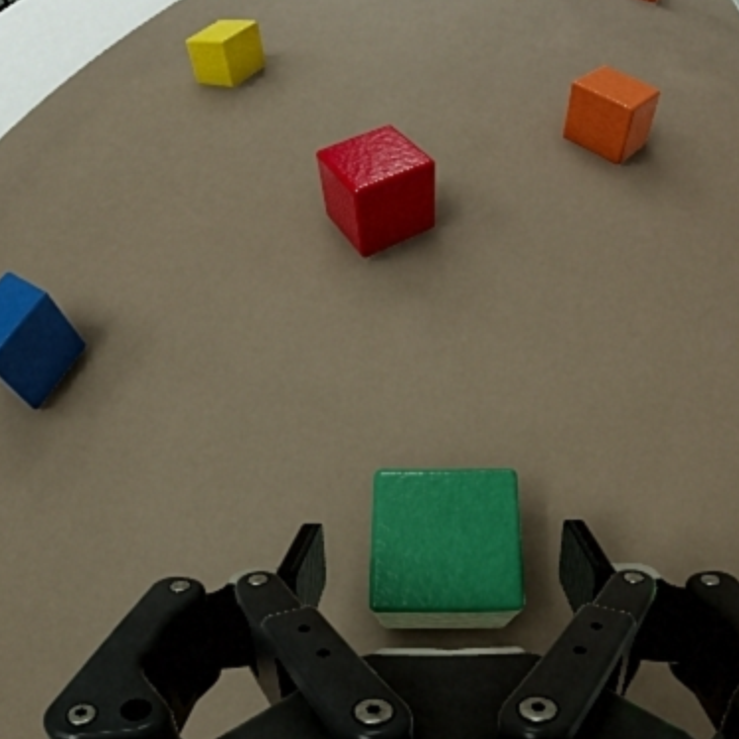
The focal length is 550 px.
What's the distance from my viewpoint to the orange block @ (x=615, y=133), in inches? about 12.8 in
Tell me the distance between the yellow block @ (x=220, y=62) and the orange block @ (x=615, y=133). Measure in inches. about 13.2 in
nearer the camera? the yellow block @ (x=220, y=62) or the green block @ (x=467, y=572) the green block
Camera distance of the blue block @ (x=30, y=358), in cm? about 25.7 cm
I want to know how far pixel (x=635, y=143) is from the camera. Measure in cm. about 33.8 cm
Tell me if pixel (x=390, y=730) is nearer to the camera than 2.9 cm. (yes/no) no
